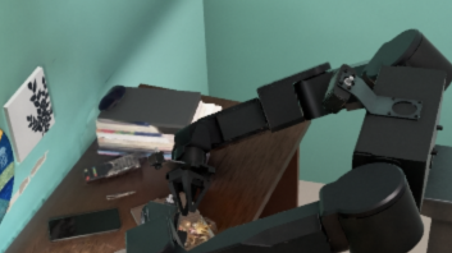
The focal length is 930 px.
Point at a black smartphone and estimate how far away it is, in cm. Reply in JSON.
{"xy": [63, 229], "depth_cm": 214.1}
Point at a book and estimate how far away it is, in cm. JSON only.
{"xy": [181, 104], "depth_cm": 232.8}
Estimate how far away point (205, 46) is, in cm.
314.2
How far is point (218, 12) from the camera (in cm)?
303.6
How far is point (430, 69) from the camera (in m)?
1.60
